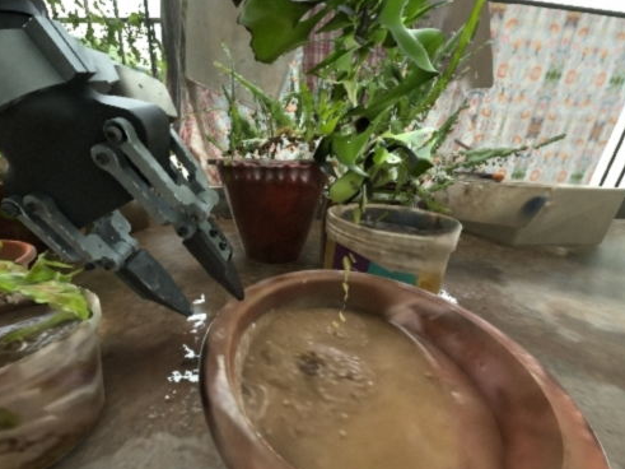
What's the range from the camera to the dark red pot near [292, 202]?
I'd estimate 548 millimetres.
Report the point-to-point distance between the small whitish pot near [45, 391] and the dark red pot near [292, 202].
Best guess: 466 millimetres.
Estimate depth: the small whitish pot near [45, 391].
Depth: 158 millimetres.
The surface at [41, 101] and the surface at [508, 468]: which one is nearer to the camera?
The closer one is the surface at [41, 101].
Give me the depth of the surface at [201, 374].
Close to 126 millimetres.
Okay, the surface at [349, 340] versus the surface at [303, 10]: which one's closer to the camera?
The surface at [303, 10] is closer to the camera.
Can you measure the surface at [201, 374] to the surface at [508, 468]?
About 168 millimetres, straight-line.
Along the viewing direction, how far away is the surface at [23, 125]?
Roughly 80 millimetres.
